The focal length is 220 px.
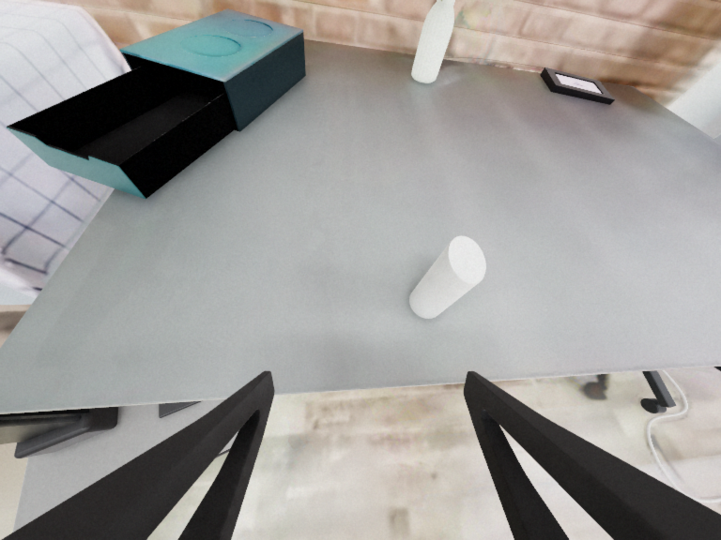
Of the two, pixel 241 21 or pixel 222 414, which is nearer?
pixel 222 414

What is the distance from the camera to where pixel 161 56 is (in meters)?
0.29

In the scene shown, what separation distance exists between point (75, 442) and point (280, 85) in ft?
3.04

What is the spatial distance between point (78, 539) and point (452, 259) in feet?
0.55

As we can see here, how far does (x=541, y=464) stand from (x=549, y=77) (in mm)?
932

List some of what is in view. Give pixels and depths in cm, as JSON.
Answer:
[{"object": "white ribbed vase", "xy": [442, 13], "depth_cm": 43.1}, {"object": "small white cylinder", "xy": [457, 272], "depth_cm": 15.2}, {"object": "black office chair", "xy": [659, 390], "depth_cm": 89.6}, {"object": "teal drawer box", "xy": [202, 96], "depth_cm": 37.5}]

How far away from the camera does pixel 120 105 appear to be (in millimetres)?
303

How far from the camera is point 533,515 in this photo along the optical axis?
7.0 centimetres

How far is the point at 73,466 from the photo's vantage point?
20.76 inches

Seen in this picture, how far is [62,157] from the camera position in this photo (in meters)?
0.24

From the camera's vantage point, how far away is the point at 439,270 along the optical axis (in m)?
0.17

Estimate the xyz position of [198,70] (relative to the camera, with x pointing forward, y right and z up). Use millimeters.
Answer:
(289, -211, 260)

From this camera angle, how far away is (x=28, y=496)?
496mm

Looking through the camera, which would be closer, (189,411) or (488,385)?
(488,385)

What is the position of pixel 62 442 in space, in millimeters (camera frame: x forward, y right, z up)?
(497, -668, -388)

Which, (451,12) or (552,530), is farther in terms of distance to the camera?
(451,12)

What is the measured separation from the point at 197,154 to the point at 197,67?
0.11 meters

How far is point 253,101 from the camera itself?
1.142ft
